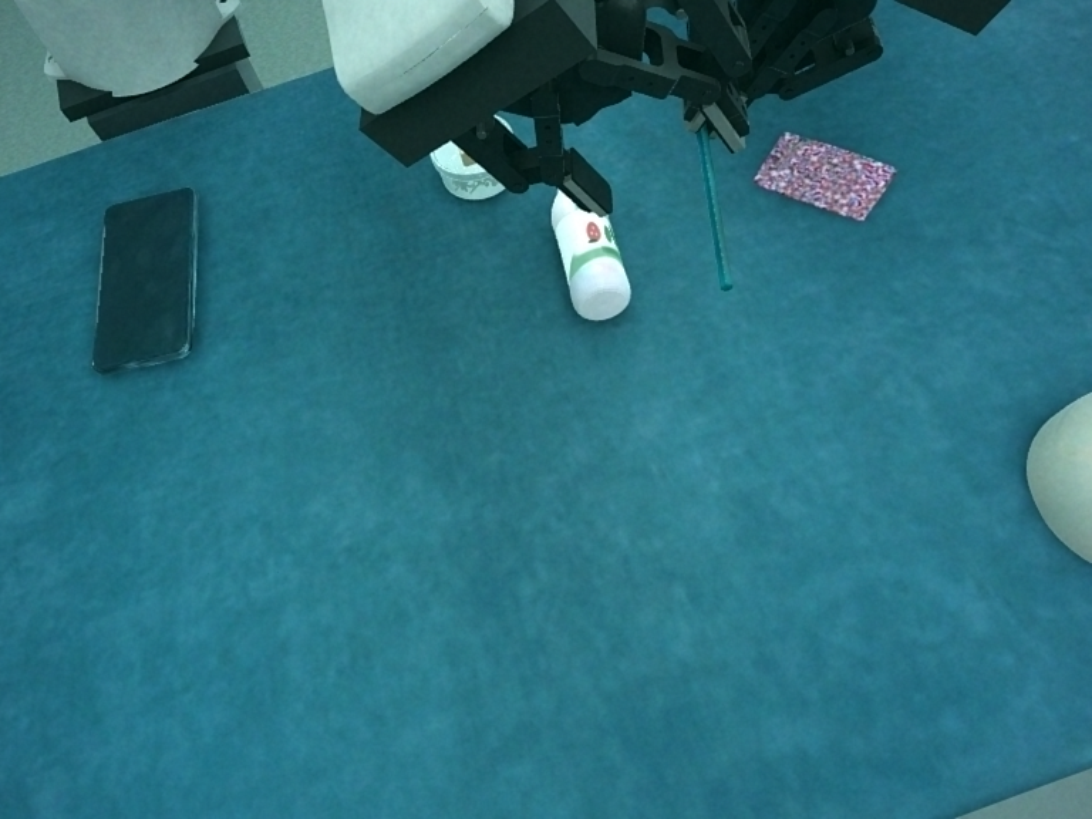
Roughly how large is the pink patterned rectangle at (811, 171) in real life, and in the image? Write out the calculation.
Actual size ≈ 8.6 cm
Opposite edges: (767, 156), (881, 195)
Size in the image = sqrt((881 - 767)^2 + (195 - 156)^2) = 120 px
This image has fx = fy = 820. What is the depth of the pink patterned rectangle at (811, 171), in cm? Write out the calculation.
Depth = focal length * actual size / size in the image = 820 * 8.6 / 120 = 58.8 cm
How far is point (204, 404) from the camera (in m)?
0.569
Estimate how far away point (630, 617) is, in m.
0.462
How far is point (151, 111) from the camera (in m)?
0.747
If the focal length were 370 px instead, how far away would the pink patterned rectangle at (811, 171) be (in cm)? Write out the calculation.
Depth = focal length * actual size / size in the image = 370 * 8.6 / 120 = 26.5 cm
